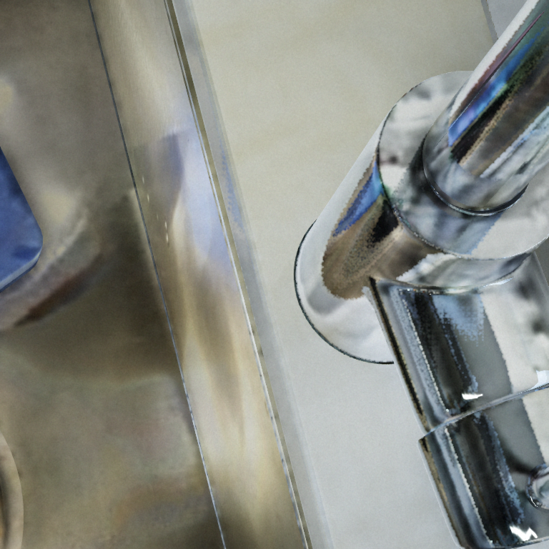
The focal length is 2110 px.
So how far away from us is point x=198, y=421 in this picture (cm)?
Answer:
79.2 cm
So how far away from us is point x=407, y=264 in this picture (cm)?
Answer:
55.7 cm
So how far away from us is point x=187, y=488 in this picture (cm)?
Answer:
79.3 cm
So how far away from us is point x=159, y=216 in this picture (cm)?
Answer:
78.4 cm
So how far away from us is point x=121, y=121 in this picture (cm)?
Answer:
82.6 cm
